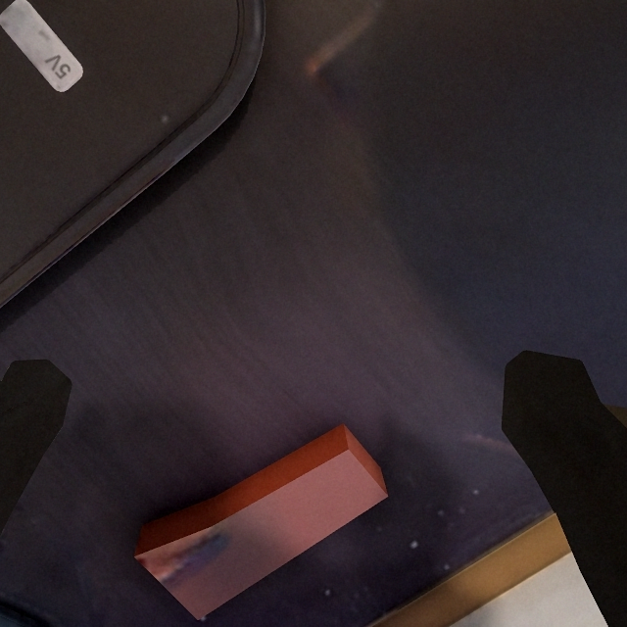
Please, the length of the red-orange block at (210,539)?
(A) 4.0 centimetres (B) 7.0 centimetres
B
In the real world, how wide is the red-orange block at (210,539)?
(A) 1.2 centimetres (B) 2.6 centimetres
B
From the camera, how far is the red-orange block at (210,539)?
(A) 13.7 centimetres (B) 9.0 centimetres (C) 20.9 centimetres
C
